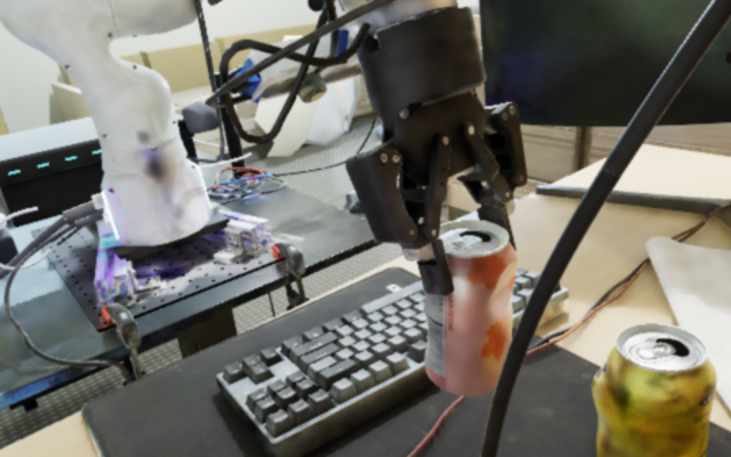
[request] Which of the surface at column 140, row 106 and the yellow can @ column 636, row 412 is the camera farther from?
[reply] surface at column 140, row 106
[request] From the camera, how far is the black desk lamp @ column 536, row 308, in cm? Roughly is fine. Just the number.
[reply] 20
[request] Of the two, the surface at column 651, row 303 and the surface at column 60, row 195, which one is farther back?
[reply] surface at column 60, row 195
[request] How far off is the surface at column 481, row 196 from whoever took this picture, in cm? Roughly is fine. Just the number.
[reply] 41
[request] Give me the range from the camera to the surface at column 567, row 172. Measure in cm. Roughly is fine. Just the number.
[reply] 220
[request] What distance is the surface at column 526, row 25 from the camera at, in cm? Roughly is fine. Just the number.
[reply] 84
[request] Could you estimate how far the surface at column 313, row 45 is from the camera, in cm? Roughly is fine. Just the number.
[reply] 33
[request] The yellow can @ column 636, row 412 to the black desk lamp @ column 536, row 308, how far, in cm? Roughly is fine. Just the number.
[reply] 23
